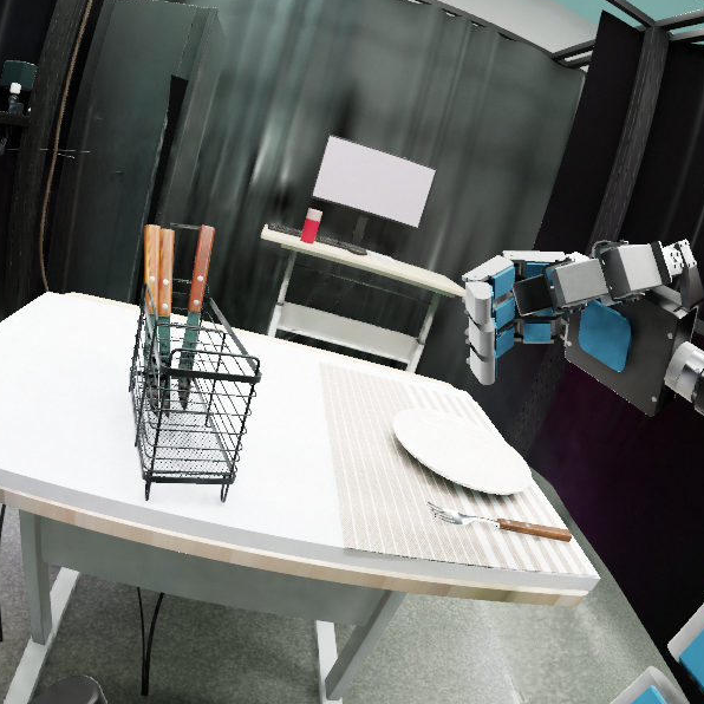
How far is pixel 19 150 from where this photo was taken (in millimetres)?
1442

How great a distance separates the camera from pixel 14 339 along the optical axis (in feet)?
1.869

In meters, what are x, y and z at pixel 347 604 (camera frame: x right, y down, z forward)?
(0.002, 0.450, 0.829)

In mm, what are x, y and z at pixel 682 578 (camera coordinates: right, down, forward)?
(1038, 646, 1215)

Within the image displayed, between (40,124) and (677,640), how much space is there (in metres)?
1.983

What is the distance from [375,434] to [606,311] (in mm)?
345

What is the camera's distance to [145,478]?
37.1 centimetres

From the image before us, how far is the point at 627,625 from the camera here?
148.6cm

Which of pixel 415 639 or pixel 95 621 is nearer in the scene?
pixel 95 621

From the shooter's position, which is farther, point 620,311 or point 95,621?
point 95,621

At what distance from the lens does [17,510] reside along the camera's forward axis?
1.112 meters

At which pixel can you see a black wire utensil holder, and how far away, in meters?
(230, 377), 0.366 meters

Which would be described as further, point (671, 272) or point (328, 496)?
point (328, 496)

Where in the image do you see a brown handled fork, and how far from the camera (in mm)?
(512,527), 517 mm

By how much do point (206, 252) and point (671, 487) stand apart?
1574 mm

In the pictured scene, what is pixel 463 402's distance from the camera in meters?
0.887

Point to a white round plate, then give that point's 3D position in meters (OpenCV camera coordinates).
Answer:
[484, 454], at (0.189, 0.140, 0.685)

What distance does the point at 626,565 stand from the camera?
1.460m

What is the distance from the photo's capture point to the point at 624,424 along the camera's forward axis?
1717mm

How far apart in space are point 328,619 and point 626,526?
1.230m
